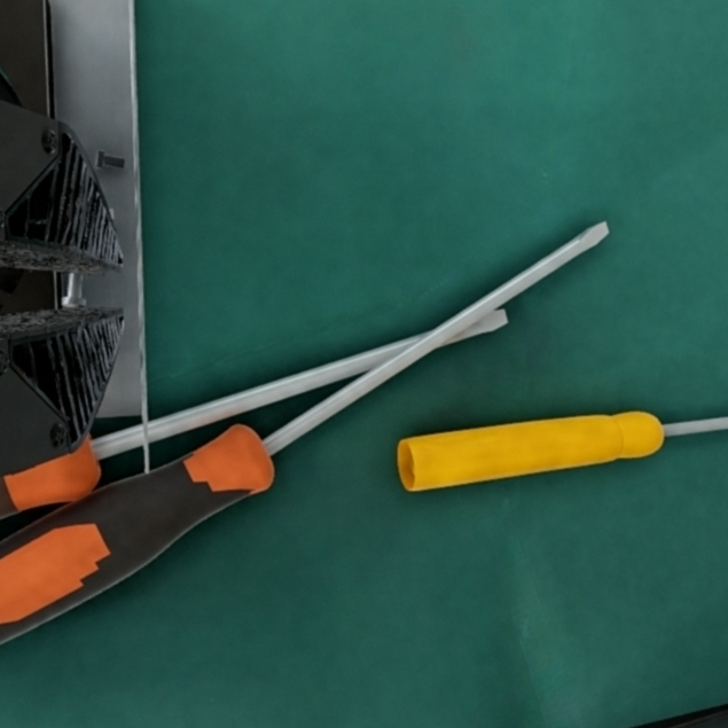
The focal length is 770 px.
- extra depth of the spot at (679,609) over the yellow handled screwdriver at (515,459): 4.7 centimetres
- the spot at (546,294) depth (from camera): 29.1 centimetres
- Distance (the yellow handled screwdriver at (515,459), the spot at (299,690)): 11.2 centimetres
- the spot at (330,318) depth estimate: 26.8 centimetres
